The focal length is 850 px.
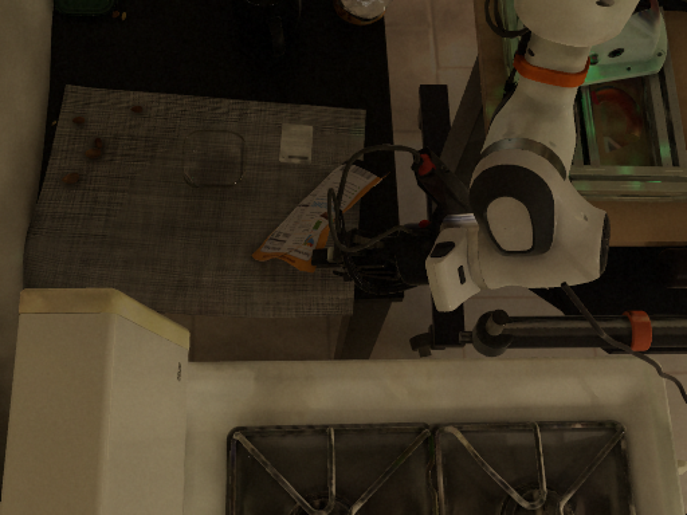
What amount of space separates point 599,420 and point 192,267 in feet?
1.840

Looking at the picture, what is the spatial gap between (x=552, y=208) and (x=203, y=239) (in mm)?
519

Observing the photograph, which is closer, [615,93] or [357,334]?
[615,93]

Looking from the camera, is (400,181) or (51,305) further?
(400,181)

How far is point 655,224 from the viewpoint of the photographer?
48.59 inches

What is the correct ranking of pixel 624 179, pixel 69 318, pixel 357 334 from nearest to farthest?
pixel 69 318
pixel 624 179
pixel 357 334

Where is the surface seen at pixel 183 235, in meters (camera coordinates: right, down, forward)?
(-0.222, -0.031, 1.174)

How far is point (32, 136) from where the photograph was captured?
3.873ft

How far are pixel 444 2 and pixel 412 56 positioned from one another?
0.629 ft

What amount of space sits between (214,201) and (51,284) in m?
0.245

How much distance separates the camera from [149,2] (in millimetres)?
1300

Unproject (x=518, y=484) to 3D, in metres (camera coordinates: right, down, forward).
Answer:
(0.195, 0.253, 0.943)

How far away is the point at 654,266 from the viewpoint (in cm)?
135.0

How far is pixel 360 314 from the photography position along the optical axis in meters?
1.258

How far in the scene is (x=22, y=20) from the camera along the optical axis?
1.137 metres

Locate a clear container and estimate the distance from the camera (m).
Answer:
(204, 149), 1.217 m

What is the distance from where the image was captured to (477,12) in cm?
134.4

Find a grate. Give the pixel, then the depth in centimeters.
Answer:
(330, 436), 89.9 centimeters

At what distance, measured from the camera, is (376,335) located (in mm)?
1394
